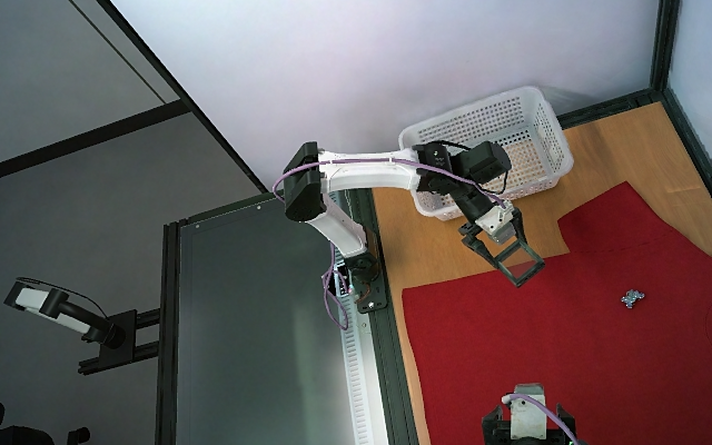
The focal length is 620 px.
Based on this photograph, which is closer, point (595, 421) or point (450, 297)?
point (595, 421)

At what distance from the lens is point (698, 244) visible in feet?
4.070

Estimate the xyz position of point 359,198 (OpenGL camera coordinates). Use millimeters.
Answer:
(10, 61, -1566)

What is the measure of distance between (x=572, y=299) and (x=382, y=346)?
1.357 ft

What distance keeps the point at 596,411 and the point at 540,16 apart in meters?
0.792

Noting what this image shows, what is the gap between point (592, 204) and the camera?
1346 mm

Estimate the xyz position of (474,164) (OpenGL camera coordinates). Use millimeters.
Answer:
(212, 104, -1101)

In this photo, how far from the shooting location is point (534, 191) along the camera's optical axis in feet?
4.568

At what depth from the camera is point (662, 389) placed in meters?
1.136

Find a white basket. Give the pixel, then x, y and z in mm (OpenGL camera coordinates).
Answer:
[530, 97], at (407, 292, -1439)

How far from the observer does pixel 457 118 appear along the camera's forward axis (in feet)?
4.827

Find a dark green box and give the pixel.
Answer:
[520,269]

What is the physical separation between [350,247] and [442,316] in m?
0.255

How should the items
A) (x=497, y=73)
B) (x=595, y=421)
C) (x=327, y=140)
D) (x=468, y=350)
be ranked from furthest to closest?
(x=327, y=140) → (x=497, y=73) → (x=468, y=350) → (x=595, y=421)

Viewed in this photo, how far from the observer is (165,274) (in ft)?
5.411

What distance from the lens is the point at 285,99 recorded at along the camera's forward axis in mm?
1378

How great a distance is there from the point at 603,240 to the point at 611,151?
0.227 m

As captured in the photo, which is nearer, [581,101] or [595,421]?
[595,421]

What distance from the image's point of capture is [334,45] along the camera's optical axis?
4.150 ft
